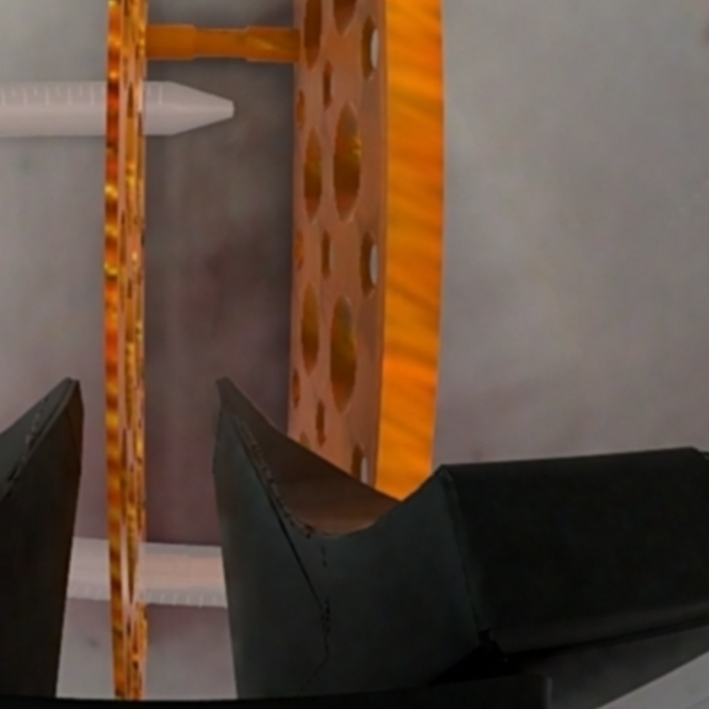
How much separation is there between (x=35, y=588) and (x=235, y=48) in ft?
0.499

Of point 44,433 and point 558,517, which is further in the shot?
point 44,433

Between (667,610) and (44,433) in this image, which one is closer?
(667,610)

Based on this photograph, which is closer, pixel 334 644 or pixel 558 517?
pixel 558 517

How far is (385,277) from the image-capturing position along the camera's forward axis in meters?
0.124

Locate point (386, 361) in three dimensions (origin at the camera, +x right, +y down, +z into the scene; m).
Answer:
(0.005, 0.001, 0.125)

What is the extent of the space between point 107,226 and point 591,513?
9.3 cm

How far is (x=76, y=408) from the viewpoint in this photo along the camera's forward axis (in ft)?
0.440

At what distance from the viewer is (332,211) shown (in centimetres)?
16.3

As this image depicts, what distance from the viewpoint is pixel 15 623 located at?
86 millimetres

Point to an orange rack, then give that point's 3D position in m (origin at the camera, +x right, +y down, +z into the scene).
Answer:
(377, 405), at (0.004, 0.008, 0.128)

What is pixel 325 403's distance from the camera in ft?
0.564

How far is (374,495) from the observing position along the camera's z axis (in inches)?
3.40

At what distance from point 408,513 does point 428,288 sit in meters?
0.085

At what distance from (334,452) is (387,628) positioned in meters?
0.117

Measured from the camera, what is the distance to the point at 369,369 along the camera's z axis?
0.440 ft

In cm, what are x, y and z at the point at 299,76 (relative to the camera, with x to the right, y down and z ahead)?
(-1.4, -7.6, 20.1)

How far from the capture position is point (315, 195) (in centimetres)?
19.3
